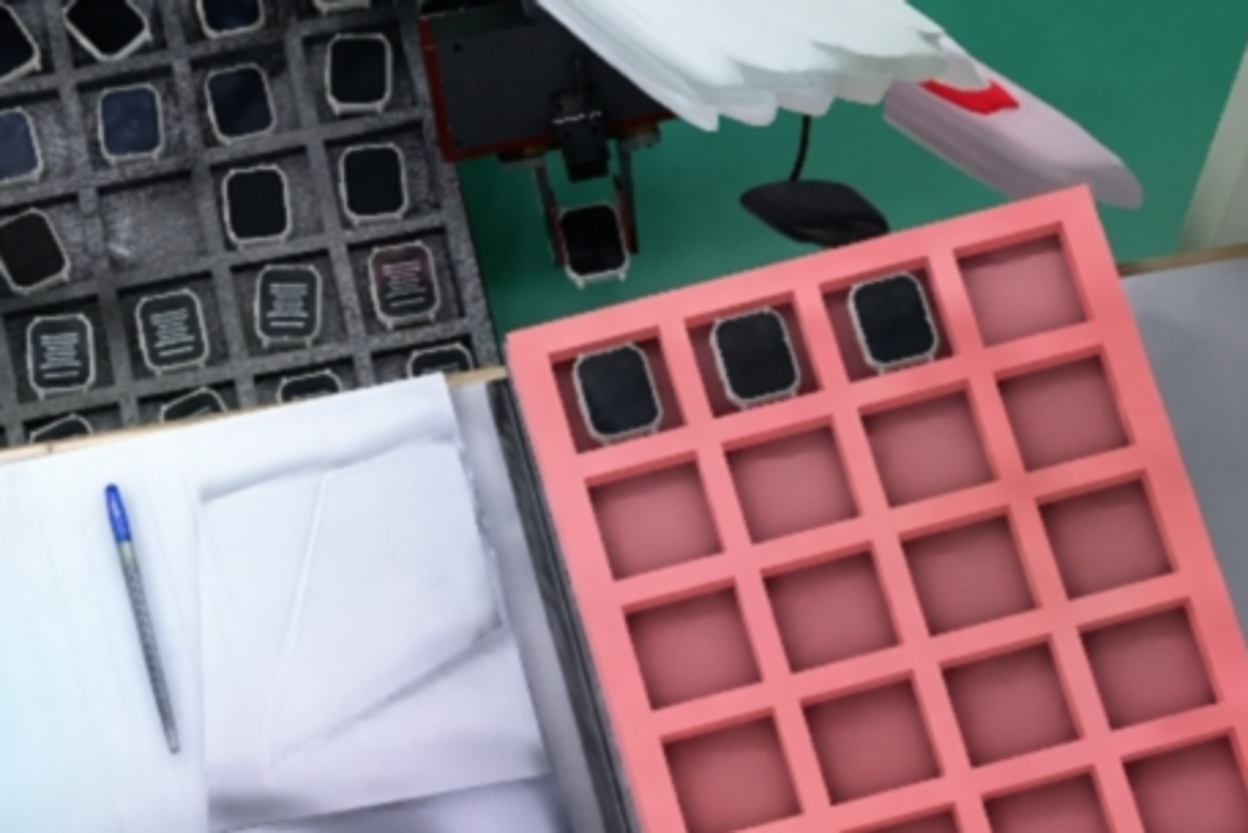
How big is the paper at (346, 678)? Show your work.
True size ≈ 18.6 cm
Edge pixels: (291, 472), (380, 805)
Size in pixels = √((380 − 291)² + (805 − 472)²) = 345 px
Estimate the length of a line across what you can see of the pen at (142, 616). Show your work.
True size ≈ 11.8 cm
Edge pixels: (123, 540), (176, 753)
Size in pixels = √((176 − 123)² + (753 − 540)²) = 219 px
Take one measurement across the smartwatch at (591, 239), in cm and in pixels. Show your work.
True size ≈ 4.9 cm
Edge pixels: (585, 205), (600, 281)
Size in pixels = √((600 − 585)² + (281 − 205)²) = 77 px
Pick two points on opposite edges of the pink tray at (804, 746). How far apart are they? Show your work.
True size ≈ 30.7 cm
Edge pixels: (603, 691), (1200, 520)
Size in pixels = √((1200 − 603)² + (691 − 520)²) = 621 px
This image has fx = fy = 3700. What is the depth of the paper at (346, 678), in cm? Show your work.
Distance from the camera = focal length × true size ÷ size in pixels = 3700 × 18.6 ÷ 345 = 199.5 cm
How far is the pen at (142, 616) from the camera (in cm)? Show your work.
Distance from the camera = focal length × true size ÷ size in pixels = 3700 × 11.8 ÷ 219 = 199.4 cm
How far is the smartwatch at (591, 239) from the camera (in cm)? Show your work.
Distance from the camera = focal length × true size ÷ size in pixels = 3700 × 4.9 ÷ 77 = 235.5 cm
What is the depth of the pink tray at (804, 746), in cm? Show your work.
Distance from the camera = focal length × true size ÷ size in pixels = 3700 × 30.7 ÷ 621 = 182.9 cm
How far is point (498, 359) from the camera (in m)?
2.161
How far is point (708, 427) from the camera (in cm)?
183.9
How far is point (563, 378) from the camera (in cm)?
186.4
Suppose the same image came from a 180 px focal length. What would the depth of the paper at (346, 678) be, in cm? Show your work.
Distance from the camera = focal length × true size ÷ size in pixels = 180 × 18.6 ÷ 345 = 9.7 cm
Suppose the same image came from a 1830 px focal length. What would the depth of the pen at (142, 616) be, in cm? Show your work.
Distance from the camera = focal length × true size ÷ size in pixels = 1830 × 11.8 ÷ 219 = 98.6 cm
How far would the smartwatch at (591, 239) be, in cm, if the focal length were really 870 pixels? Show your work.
Distance from the camera = focal length × true size ÷ size in pixels = 870 × 4.9 ÷ 77 = 55.4 cm
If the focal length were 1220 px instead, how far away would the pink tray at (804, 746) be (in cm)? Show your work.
Distance from the camera = focal length × true size ÷ size in pixels = 1220 × 30.7 ÷ 621 = 60.3 cm
